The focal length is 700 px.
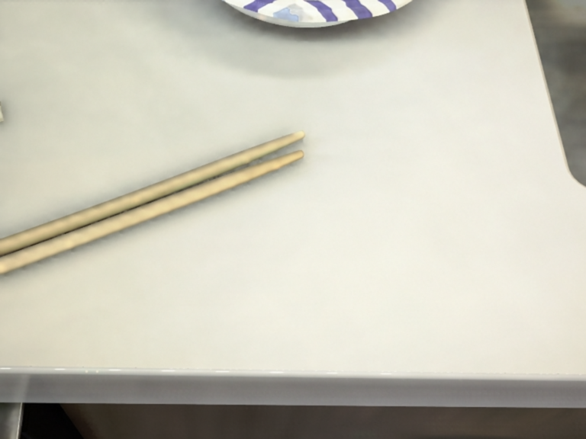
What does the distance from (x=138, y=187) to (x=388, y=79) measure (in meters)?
0.127

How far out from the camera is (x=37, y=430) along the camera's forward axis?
300 millimetres

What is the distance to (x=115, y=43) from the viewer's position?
0.320 m

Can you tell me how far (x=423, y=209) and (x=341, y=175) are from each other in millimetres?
37

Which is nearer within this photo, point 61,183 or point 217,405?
point 61,183

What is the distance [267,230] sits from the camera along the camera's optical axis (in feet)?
0.917

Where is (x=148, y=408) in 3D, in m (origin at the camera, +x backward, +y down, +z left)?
(-0.311, 0.084, 0.064)

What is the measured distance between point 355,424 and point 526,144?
15.7 centimetres

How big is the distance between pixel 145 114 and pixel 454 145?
0.137 m

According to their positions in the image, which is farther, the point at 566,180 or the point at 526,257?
the point at 566,180

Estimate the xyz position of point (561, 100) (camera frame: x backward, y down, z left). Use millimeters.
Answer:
(-558, -96, -215)

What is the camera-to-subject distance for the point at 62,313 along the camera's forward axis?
0.254 metres

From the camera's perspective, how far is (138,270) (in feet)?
0.870

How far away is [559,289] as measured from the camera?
280 mm

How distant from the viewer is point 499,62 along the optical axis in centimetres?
33.9

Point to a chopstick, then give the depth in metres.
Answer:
(253, 153), 0.290 metres

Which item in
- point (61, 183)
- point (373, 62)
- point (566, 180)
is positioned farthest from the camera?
point (373, 62)

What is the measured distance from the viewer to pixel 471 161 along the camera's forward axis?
0.307 metres
